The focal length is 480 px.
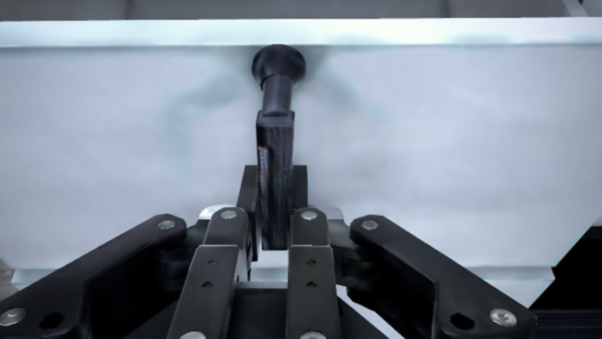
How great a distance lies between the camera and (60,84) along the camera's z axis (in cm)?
17.6

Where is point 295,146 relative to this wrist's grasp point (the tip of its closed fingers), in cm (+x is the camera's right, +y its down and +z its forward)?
(0.8, -1.7, 0.5)

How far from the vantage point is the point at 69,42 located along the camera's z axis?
0.163m

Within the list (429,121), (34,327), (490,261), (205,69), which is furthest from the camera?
(490,261)

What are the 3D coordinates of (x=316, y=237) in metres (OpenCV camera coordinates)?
(0.005, 0.020, 0.141)

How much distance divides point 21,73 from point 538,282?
0.291 m

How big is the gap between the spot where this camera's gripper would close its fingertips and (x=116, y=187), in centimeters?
8.2

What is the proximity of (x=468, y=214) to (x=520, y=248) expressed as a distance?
5.2 cm

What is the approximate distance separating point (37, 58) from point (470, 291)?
15.7 cm

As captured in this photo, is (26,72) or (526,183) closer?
(26,72)

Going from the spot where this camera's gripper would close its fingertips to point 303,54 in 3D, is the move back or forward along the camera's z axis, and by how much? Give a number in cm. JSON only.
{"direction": "back", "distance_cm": 3.3}

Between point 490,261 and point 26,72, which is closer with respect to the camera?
point 26,72

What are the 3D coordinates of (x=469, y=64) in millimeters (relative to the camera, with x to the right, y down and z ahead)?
(59, -37, 169)

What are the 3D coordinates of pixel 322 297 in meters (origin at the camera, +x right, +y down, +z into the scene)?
(0.005, 0.030, 0.112)

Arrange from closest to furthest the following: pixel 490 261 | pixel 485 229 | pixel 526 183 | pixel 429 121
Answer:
pixel 429 121 → pixel 526 183 → pixel 485 229 → pixel 490 261

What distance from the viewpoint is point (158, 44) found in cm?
16.3

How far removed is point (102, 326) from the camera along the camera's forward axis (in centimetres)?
13.6

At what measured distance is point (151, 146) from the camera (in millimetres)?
203

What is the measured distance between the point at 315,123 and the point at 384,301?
7.6 centimetres

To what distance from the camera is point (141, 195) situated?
0.757 feet

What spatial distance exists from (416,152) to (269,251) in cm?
11.1

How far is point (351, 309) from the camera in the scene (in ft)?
0.392

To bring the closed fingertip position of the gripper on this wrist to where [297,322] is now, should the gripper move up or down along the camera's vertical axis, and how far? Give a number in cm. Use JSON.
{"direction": "down", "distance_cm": 2.6}

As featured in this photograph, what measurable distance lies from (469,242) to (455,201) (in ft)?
0.145

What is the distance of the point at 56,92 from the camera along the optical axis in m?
0.179

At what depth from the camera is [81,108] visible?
7.30 inches

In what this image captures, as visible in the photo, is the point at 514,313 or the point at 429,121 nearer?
the point at 514,313
